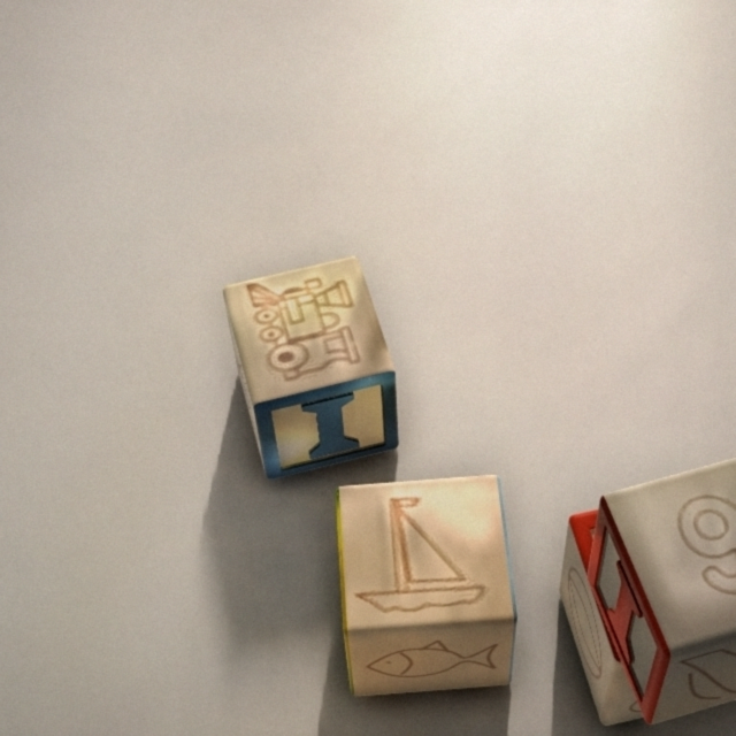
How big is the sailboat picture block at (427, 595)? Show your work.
Physical size ≈ 4.0 cm
Endpoints: (419, 480), (435, 689)
Size in pixels = √((435 - 419)² + (689 - 480)²) = 210 px
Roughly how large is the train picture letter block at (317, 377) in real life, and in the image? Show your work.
Physical size ≈ 4.1 cm
Endpoints: (291, 270), (339, 462)
Size in pixels = √((339 - 291)² + (462 - 270)²) = 198 px
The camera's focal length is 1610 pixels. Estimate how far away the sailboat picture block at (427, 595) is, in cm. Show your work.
Distance = focal length · physical size / size in pixels = 1610 · 4.0 / 210 = 30.7 cm
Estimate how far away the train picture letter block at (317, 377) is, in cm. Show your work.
Distance = focal length · physical size / size in pixels = 1610 · 4.1 / 198 = 33.3 cm
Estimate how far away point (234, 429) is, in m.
0.339
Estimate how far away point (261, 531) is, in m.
0.325
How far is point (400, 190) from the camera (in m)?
0.373
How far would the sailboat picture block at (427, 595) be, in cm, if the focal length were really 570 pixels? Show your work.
Distance = focal length · physical size / size in pixels = 570 · 4.0 / 210 = 10.9 cm
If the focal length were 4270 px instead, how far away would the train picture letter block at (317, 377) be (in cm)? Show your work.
Distance = focal length · physical size / size in pixels = 4270 · 4.1 / 198 = 88.4 cm
